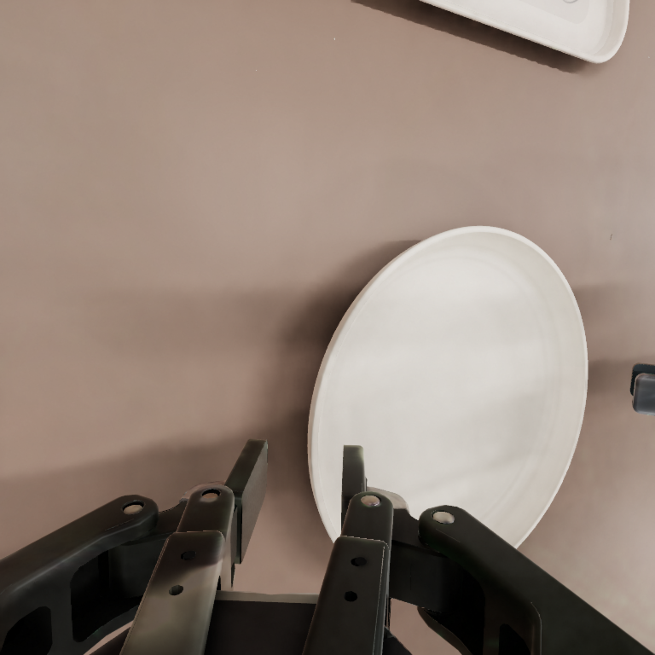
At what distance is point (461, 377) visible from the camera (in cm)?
25.1

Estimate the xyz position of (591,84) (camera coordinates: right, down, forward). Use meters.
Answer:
(0.178, -0.164, 0.284)

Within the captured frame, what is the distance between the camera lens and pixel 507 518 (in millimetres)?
267

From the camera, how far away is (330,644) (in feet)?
0.213

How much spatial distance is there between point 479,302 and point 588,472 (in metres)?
0.198

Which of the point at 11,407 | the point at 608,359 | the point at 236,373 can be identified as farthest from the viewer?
the point at 608,359

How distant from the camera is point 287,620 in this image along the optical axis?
0.256 feet

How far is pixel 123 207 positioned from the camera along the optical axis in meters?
0.161

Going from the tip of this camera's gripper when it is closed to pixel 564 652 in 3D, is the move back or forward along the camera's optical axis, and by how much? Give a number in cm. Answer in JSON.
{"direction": "back", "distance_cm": 9.0}

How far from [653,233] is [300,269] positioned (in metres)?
0.317

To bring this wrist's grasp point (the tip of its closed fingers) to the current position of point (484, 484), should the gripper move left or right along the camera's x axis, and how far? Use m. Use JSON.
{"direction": "right", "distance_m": 0.108}

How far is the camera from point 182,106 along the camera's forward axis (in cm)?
16.7

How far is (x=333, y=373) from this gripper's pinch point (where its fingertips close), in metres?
0.055

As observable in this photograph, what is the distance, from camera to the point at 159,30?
16.0 centimetres

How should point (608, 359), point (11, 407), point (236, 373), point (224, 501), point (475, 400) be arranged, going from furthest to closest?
point (608, 359)
point (475, 400)
point (236, 373)
point (11, 407)
point (224, 501)

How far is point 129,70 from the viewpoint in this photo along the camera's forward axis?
157 mm

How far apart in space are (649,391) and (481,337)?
0.096 meters

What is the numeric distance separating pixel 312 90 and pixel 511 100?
0.133 metres

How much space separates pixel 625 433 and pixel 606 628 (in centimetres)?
35.5

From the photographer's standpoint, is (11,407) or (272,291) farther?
(272,291)

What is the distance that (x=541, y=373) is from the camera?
27.9 centimetres

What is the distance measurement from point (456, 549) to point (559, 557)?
0.312 metres

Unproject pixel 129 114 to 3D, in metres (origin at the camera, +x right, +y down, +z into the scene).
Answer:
(-0.074, -0.080, 0.158)

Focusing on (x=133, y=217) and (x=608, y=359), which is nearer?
(x=133, y=217)

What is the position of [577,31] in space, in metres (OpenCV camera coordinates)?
(0.158, -0.186, 0.266)

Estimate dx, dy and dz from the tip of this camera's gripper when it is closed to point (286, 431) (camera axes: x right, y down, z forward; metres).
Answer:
(-0.013, -0.004, 0.047)

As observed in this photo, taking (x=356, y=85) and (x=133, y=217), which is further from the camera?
(x=356, y=85)
